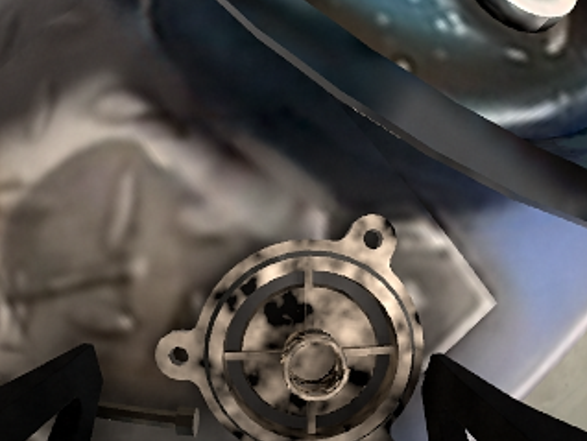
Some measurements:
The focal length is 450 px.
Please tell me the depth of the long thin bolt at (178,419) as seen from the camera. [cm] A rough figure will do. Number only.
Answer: 11
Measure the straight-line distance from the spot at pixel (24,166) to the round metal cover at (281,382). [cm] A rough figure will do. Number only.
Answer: 10
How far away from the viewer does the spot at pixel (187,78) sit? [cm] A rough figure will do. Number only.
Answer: 13
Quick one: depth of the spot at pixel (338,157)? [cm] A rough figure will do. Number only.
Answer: 13
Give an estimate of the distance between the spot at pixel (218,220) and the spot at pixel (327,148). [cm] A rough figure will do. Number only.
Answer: 4
